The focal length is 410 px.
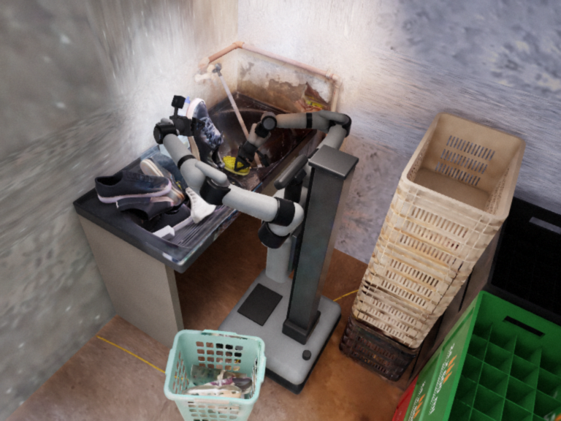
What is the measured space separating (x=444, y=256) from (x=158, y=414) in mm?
1416

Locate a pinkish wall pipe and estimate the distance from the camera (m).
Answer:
[302, 65], 1.931 m

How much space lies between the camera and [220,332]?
1.712 meters

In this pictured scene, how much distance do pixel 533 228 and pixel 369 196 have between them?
2.560 ft

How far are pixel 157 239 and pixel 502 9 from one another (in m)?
1.461

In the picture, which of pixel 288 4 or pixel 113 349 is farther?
pixel 113 349

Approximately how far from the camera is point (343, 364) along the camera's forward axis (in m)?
2.099

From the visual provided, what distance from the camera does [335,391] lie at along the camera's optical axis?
6.566 ft

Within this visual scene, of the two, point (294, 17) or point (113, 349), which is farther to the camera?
point (113, 349)

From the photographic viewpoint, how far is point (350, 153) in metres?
2.119

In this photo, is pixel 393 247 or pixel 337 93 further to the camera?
pixel 337 93

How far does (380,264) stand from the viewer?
5.369 ft

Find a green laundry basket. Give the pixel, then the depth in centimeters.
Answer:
[256,345], 172.9 centimeters

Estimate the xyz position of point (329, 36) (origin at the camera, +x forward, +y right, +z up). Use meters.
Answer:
(1.807, 0.212, 0.759)

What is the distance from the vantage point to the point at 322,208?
4.489 feet

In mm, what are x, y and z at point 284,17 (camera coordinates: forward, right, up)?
(1863, 18, 864)

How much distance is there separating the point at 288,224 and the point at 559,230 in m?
1.272

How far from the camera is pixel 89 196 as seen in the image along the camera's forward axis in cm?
164.4

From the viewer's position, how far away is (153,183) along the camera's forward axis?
1.651m

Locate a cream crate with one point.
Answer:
(415, 280)
